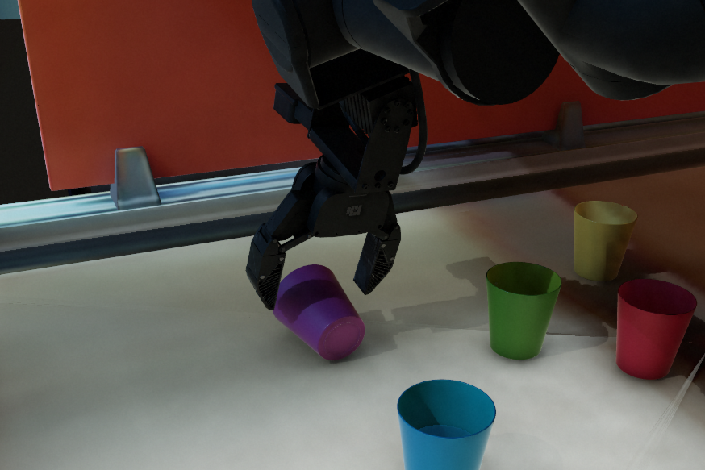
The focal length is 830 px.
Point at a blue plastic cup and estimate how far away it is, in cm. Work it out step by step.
Pixel: (441, 458)
Opposite edges: (400, 432), (483, 456)
Span in pixels = √((483 - 400)² + (456 - 432)²) = 86 px
Physical span ≈ 6.5 cm
Depth = focal length × physical span / span in pixels = 830 × 6.5 / 86 = 62.7 cm
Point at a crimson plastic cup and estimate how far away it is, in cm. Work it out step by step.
Pixel: (647, 307)
Opposite edges: (655, 379), (657, 279)
Span in pixels = √((657 - 655)² + (379 - 279)²) = 100 px
Physical span ≈ 10.1 cm
Depth = focal length × physical span / span in pixels = 830 × 10.1 / 100 = 83.8 cm
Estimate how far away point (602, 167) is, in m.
1.356
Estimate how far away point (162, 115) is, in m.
1.015
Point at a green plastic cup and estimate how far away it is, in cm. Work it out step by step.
Pixel: (527, 293)
Opposite edges: (524, 262), (524, 359)
Span in pixels = 359 - 262 = 97 px
Physical span ≈ 10.1 cm
Depth = focal length × physical span / span in pixels = 830 × 10.1 / 97 = 86.4 cm
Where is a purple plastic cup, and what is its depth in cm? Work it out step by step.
Pixel: (328, 310)
Opposite edges: (285, 276), (357, 348)
Span in pixels = √((357 - 285)² + (348 - 276)²) = 102 px
Physical span ≈ 10.2 cm
Depth = focal length × physical span / span in pixels = 830 × 10.2 / 102 = 83.0 cm
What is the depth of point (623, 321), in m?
0.807
